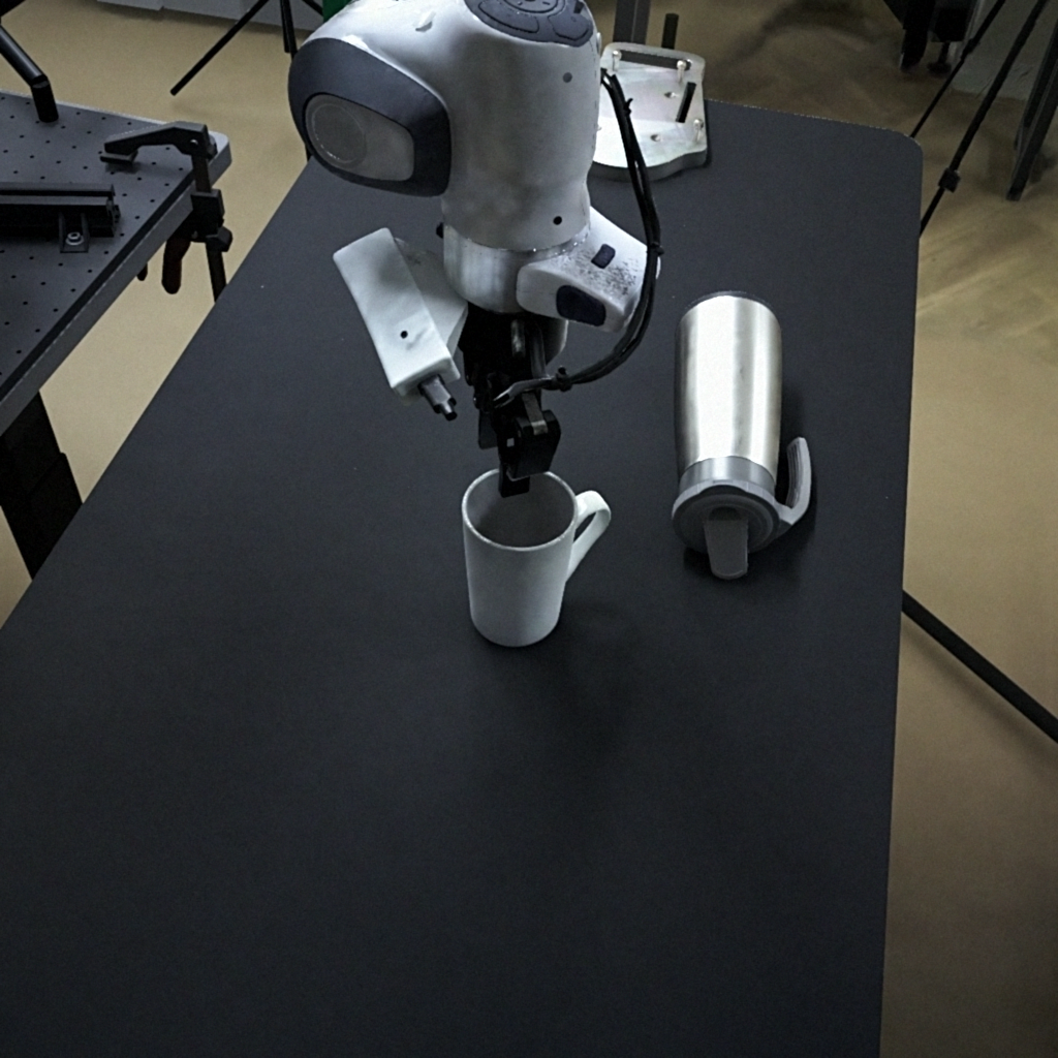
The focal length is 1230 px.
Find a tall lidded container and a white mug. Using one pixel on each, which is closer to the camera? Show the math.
Tall lidded container: at (738, 435), depth: about 100.3 cm
White mug: at (508, 595), depth: about 90.2 cm
Comparison: 90.2 < 100.3
Closer to the camera: white mug
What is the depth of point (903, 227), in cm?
135.2
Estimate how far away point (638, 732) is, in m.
0.913
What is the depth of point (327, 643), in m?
0.954
